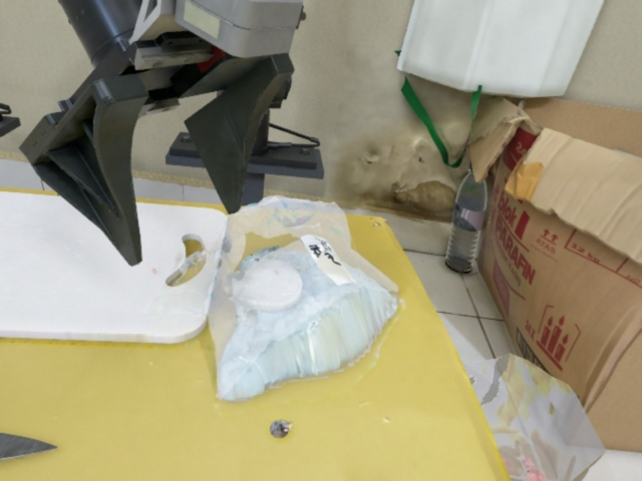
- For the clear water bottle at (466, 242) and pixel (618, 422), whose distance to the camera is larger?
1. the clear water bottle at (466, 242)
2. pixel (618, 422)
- 1.
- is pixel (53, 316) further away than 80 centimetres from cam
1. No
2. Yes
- 1.
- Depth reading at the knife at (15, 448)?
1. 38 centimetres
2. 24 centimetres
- 2.
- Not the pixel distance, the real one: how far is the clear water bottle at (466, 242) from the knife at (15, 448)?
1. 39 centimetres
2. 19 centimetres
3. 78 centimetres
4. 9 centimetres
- 3.
